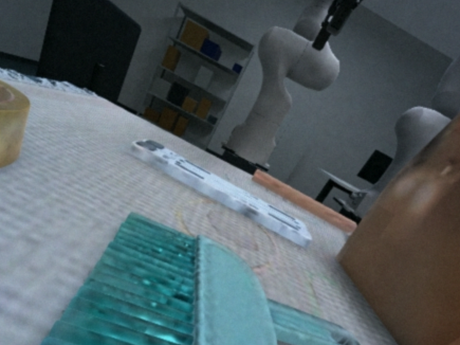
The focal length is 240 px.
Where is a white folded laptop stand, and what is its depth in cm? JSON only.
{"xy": [304, 237], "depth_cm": 32.1}
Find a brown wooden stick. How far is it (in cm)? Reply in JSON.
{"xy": [276, 184], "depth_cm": 52.7}
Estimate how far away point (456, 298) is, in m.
0.194
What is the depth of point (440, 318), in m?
0.199
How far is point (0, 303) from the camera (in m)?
0.101
